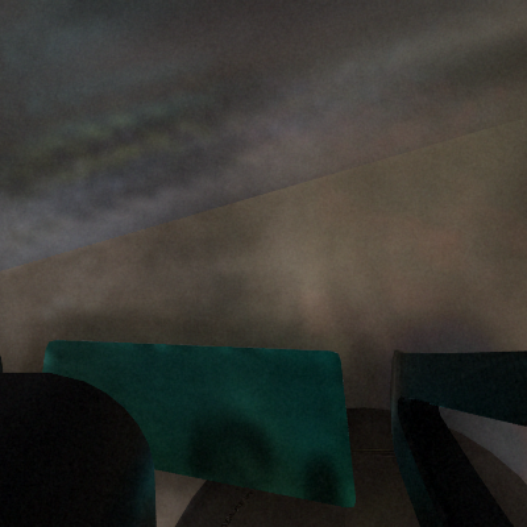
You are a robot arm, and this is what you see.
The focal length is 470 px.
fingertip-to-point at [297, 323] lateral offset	0.025 m right
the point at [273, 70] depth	0.115 m
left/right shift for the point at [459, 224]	0.068 m right
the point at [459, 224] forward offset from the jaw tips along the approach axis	0.026 m
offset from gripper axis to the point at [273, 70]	0.019 m right and 0.070 m up
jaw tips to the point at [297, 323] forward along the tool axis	0.017 m
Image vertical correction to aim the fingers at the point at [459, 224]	Up
